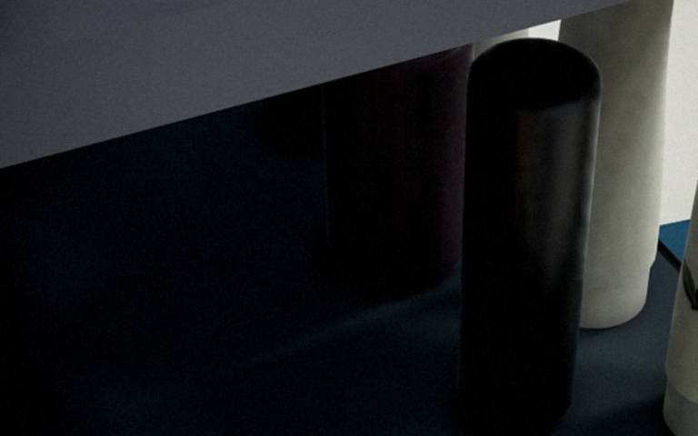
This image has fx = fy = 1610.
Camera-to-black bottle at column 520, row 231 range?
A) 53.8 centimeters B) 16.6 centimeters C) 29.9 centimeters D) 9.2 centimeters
A
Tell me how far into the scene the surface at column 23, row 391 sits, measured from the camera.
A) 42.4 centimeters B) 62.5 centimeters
B
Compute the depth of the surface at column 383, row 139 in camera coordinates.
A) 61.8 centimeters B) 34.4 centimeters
A
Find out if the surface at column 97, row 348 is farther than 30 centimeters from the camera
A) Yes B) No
A
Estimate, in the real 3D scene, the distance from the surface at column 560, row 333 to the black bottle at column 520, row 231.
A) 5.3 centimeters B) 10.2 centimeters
A
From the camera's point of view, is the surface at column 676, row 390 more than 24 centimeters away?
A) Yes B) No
A
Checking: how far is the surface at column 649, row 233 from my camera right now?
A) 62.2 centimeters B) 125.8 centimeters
A
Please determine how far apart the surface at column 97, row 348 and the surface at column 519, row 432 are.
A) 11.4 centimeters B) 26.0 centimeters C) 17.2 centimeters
C
